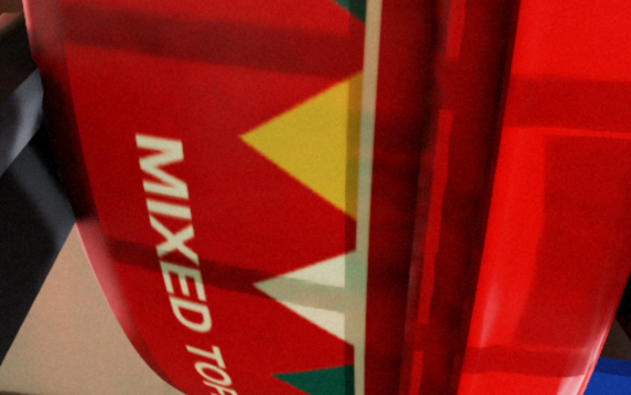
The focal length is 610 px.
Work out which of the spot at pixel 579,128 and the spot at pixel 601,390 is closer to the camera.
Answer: spot at pixel 579,128
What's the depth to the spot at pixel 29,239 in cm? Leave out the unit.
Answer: 6.9
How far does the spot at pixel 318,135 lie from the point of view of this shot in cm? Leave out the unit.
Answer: 6.1
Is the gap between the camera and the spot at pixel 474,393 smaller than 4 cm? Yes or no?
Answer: No.
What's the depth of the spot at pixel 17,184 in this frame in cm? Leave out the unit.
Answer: 7.2
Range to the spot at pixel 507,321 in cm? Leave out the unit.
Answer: 6.1
